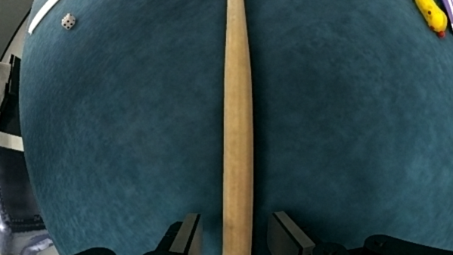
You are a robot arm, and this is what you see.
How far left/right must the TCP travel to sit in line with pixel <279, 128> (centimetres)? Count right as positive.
2.4

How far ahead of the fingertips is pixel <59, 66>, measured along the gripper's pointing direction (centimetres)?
7.4

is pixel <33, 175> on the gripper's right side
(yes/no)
No

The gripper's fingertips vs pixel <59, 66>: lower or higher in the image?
Lower

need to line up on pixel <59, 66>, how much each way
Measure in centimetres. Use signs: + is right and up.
(-20.7, 12.1)

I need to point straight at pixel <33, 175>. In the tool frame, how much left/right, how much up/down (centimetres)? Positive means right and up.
(-23.2, -1.4)

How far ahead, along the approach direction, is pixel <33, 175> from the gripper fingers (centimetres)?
5.6

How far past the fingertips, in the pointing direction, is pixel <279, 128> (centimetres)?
1.7

